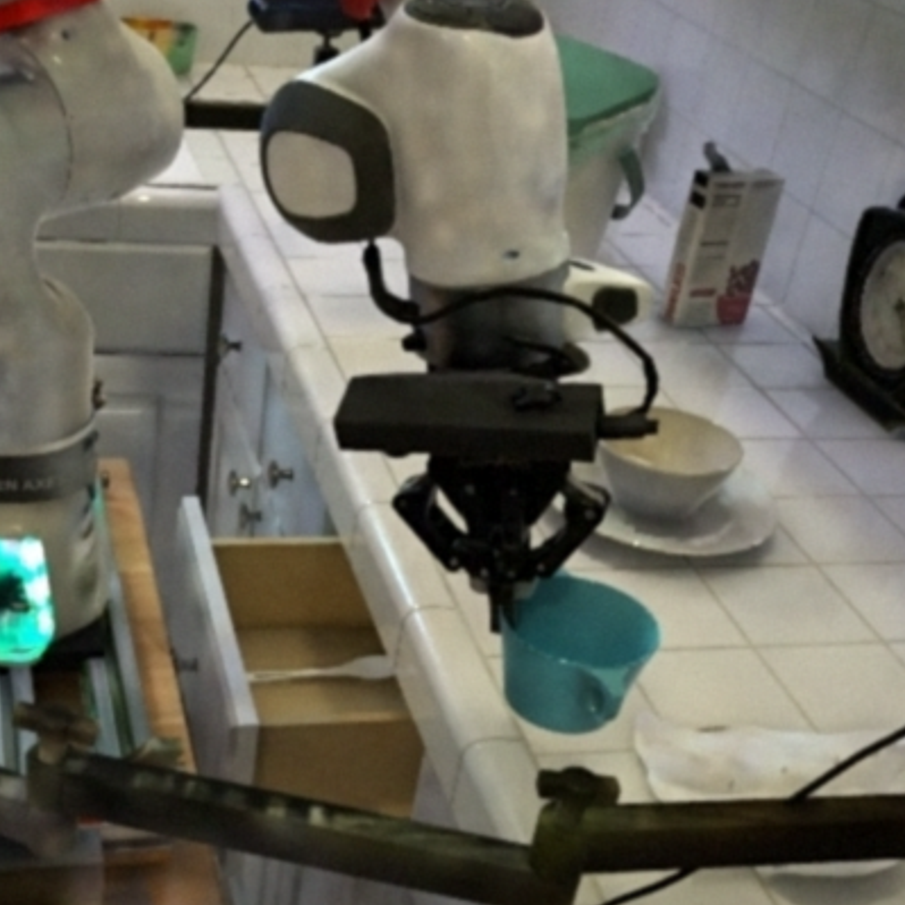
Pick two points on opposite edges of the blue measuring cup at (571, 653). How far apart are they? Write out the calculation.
Physical size ≈ 9.0 cm
Endpoints: (499, 610), (630, 689)
Size in pixels = √((630 - 499)² + (689 - 610)²) = 153 px
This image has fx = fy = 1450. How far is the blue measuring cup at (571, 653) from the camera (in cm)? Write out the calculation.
Depth = focal length × physical size / size in pixels = 1450 × 9.0 / 153 = 85.3 cm
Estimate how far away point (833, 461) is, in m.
1.38
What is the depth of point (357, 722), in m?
1.12
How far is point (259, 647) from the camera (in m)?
1.35
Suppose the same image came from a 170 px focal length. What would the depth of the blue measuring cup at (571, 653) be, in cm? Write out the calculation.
Depth = focal length × physical size / size in pixels = 170 × 9.0 / 153 = 10.0 cm
